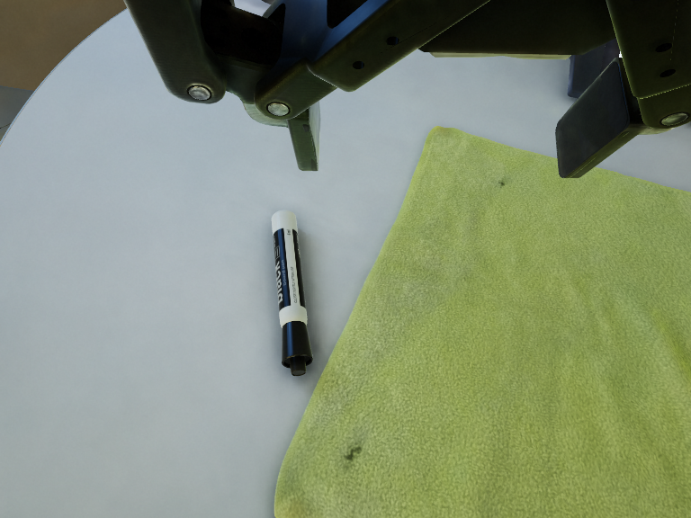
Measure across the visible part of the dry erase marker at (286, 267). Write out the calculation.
Actual span ≈ 1.7 cm
Opposite edges: (275, 269), (301, 266)
Span in pixels = √((301 - 275)² + (269 - 266)²) = 26 px
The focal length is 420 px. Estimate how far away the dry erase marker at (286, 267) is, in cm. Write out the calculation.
Depth = focal length · actual span / span in pixels = 420 · 1.7 / 26 = 27.5 cm
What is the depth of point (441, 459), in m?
0.22
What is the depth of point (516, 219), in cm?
34.2
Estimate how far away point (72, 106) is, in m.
0.38
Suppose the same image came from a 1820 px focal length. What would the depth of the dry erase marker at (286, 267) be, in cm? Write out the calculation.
Depth = focal length · actual span / span in pixels = 1820 · 1.7 / 26 = 119.0 cm
